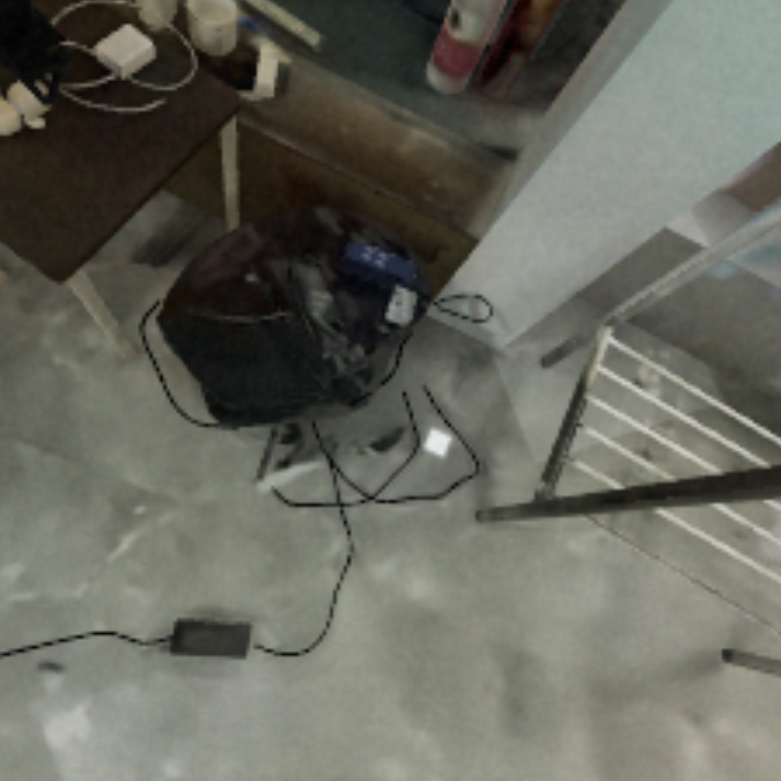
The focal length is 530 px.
Which of the brown furniture seen at (43, 171) and the black bag seen at (234, 331) is the camera farther from? Answer: the black bag
The black bag seen at (234, 331) — how long is it in m? Roughly is fine. Answer: 0.26 metres
How wide is the black bag seen at (234, 331) in m? Roughly is fine. Answer: 0.16 metres
